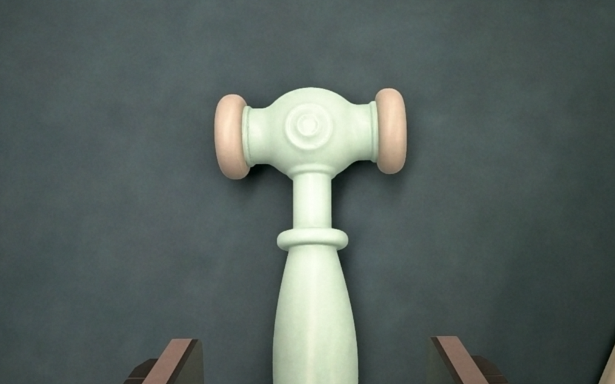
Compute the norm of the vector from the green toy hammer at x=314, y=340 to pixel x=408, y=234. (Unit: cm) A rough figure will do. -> 7
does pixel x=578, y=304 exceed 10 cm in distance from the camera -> Yep.
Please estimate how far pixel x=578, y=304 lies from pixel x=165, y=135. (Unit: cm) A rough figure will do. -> 18
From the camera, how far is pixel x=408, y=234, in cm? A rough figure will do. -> 24
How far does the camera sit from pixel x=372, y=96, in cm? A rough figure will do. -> 26
